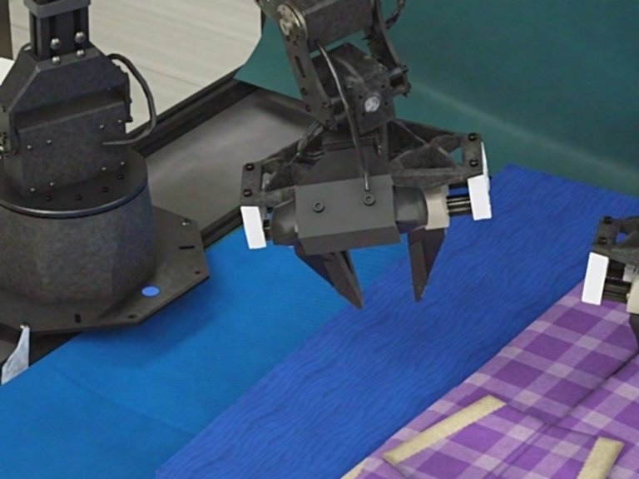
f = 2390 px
I'd like to know the distance between the point at x=320, y=140 and the point at x=160, y=380.
a) 0.77 meters
b) 3.61 meters
c) 0.35 meters
d) 1.67 meters
c
How far away from the viewer does the point at x=507, y=242 sit?
a) 1.02 meters
b) 5.18 meters
c) 3.01 meters
d) 1.75 meters
d
Measure the point at x=623, y=21 to the point at x=507, y=242, straight line.
a) 0.29 meters
b) 0.06 meters
c) 0.60 meters
d) 0.14 meters
a
Tell me the distance from the viewpoint to the point at x=637, y=466.
a) 1.49 meters
b) 0.86 meters
a
I want to know how far the point at x=441, y=170 is from the point at x=637, y=466.
a) 0.39 meters
b) 0.23 meters
b
